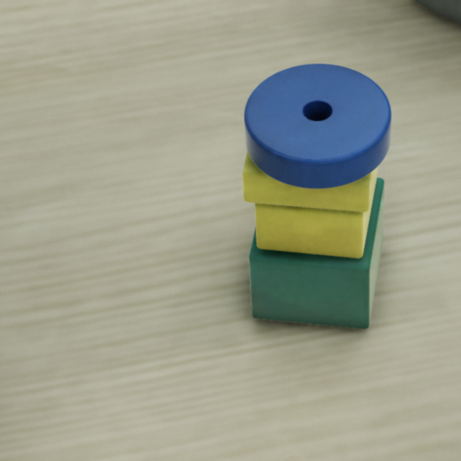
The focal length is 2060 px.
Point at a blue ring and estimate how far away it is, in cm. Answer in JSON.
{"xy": [312, 146], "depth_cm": 51.0}
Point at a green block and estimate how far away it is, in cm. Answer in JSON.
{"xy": [301, 274], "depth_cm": 54.0}
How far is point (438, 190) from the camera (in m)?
0.588
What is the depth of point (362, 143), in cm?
51.0
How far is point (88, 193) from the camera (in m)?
0.594
